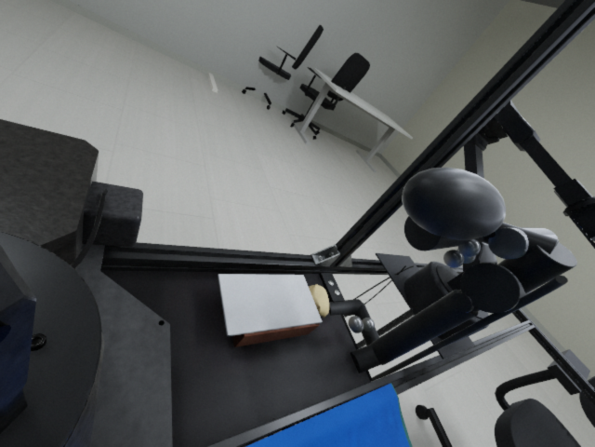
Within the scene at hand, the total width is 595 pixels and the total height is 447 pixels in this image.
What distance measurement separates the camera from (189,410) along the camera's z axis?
0.617 feet

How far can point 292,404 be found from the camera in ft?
0.752

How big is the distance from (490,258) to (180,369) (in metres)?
0.431

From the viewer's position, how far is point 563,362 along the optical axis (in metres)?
0.606

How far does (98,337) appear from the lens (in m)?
0.099

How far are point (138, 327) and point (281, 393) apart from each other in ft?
0.465

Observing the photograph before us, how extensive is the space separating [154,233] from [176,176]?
1.558 ft

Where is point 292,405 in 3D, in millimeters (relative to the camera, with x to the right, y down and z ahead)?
(-5, 169, 229)

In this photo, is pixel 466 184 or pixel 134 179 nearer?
pixel 466 184

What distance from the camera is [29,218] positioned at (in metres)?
0.144

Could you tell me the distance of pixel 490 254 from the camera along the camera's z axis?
377mm

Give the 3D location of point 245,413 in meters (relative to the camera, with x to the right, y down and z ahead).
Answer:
(-0.043, 0.158, 0.206)

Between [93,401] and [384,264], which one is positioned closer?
[93,401]

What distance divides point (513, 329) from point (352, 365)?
51.9 centimetres

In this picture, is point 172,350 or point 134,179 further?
point 134,179

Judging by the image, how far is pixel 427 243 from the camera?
7.74 inches

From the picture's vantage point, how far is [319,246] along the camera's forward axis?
174.5cm
